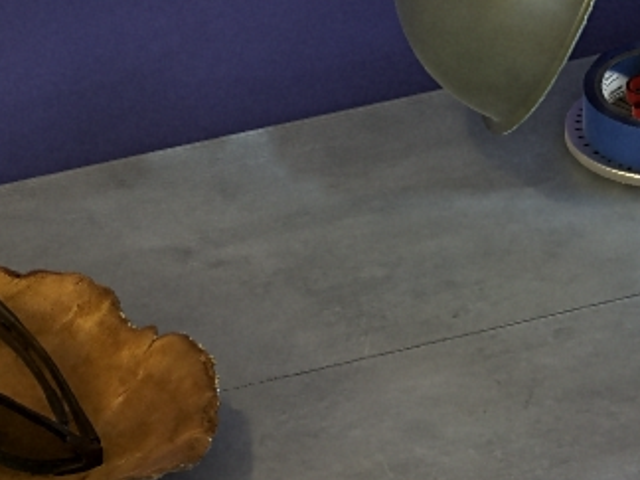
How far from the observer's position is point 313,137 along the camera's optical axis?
3067 mm

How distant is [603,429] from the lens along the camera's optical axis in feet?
9.31

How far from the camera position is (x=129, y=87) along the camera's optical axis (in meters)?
3.06

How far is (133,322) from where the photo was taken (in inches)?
114.94

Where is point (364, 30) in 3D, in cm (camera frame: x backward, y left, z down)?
(-310.2, -2.4, -11.1)

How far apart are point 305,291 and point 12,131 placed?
0.20 m

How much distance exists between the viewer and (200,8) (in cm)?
305.1

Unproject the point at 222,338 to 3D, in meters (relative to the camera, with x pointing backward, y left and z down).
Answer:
(-2.907, 0.049, 0.049)

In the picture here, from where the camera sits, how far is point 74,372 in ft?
9.28

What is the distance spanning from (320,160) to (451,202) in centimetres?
7.9

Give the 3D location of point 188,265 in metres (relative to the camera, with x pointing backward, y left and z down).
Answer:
(-2.963, 0.067, 0.013)

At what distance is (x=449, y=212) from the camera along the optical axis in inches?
118.25

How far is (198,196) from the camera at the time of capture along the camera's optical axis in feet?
9.90

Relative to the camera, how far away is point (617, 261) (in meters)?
2.96
